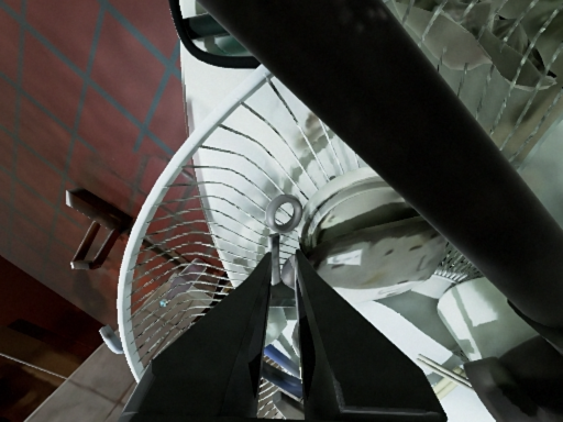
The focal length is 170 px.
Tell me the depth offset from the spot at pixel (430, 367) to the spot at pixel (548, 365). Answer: -0.023 m
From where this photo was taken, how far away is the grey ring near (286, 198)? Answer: 0.100 m
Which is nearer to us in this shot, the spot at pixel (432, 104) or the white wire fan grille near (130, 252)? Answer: the spot at pixel (432, 104)
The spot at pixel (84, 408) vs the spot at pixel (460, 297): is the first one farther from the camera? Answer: yes
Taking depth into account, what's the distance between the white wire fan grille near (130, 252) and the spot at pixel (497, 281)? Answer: 0.145 m
